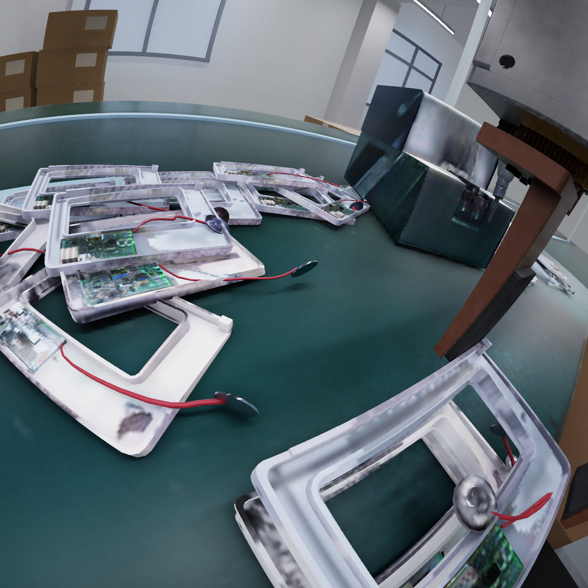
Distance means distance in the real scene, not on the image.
range point (551, 105) to point (203, 163) = 12.8 inches
point (345, 181) z-depth = 15.7 inches
direct distance point (164, 440)–point (345, 181) = 15.6 inches
